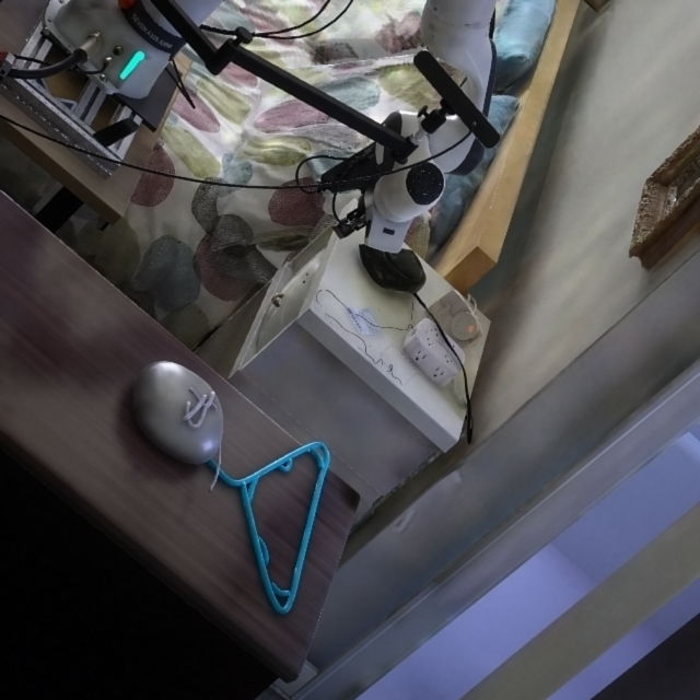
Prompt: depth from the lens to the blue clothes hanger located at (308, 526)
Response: 3.80 metres.

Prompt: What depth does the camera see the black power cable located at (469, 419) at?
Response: 4.63 metres.

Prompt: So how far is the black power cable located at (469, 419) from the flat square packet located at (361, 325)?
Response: 0.27 metres.

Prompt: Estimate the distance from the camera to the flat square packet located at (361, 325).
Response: 4.55 metres.

